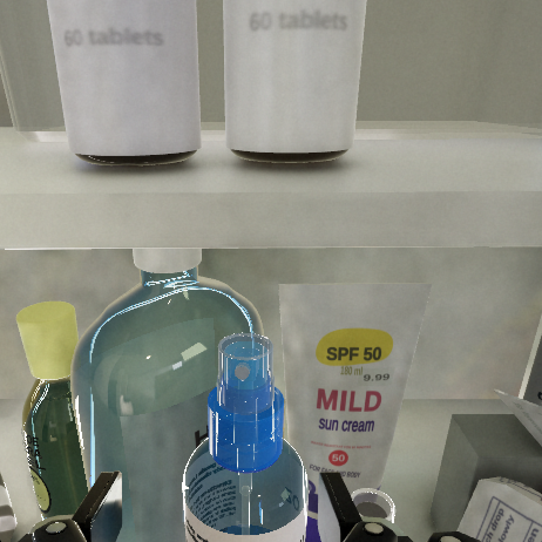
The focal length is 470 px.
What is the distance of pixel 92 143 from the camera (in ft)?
0.485

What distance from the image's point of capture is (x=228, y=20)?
0.155 m

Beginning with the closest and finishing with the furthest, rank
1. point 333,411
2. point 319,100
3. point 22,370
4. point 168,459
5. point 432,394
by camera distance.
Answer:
1. point 319,100
2. point 168,459
3. point 333,411
4. point 22,370
5. point 432,394

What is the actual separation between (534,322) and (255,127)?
391 millimetres

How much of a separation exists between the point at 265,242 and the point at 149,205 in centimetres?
3.1

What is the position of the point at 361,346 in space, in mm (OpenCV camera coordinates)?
(49, 42, 260)

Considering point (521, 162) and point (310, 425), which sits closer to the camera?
point (521, 162)

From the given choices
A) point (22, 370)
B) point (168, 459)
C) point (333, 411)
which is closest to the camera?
point (168, 459)

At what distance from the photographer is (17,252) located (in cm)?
39.7

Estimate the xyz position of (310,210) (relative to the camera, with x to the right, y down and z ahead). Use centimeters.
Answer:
(1.0, -1.5, 12.2)

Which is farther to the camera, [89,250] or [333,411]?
[89,250]

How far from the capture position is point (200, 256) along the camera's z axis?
0.678 feet

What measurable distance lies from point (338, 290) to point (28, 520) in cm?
27.1

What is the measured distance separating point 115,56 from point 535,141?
0.205 m

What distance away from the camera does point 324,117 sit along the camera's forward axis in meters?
0.154

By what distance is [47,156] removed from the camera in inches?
7.41

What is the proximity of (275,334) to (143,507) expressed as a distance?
0.249 metres

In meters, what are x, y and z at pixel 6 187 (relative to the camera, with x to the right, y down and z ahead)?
(-0.071, -0.022, 0.125)

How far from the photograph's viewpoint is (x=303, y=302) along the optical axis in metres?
0.256

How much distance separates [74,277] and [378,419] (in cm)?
28.3

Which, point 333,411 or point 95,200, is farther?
point 333,411

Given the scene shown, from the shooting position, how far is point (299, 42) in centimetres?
14.5

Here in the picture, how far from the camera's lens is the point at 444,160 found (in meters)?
0.180
